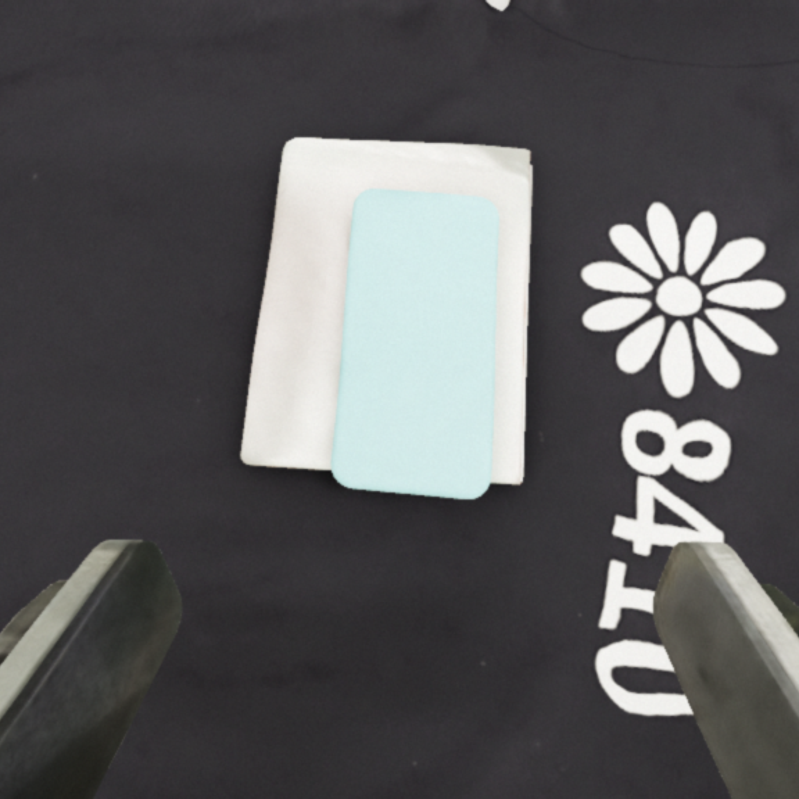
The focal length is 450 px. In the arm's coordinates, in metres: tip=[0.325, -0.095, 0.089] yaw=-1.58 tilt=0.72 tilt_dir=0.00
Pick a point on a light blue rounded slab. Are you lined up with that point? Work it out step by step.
Light blue rounded slab: pixel (429, 273)
Spot straight below the gripper: (426, 495)
Error right in the picture ≈ 0.000 m
Error up in the picture ≈ 0.100 m
Picture right, in the arm's axes = (cos(yaw), sin(yaw)) = (cos(-1.58), sin(-1.58)) = (-0.009, -1.000)
Picture up, in the arm's axes = (-sin(yaw), cos(yaw)) = (1.000, -0.009)
Move = error right · picture right + error up · picture up = 0.000 · (-0.009, -1.000) + 0.100 · (1.000, -0.009) = (0.100, -0.001) m
Goal = tip + move = (0.325, -0.095) + (0.100, -0.001) = (0.425, -0.096) m
Distance to move = √(0.100² + (-0.001)²) = 0.100 m
Lined up (within 0.02 m)? 0.100 ≥ 0.02, so no
